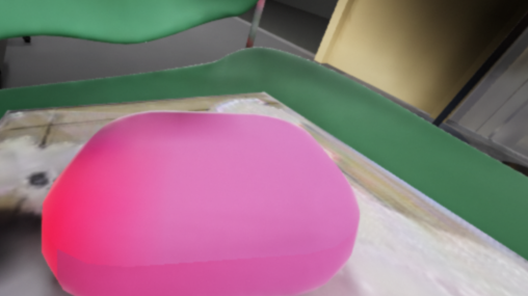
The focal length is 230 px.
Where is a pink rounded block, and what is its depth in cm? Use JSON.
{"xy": [109, 239], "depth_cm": 5.1}
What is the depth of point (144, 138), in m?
0.080
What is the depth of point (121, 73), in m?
1.134
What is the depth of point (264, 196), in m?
0.062
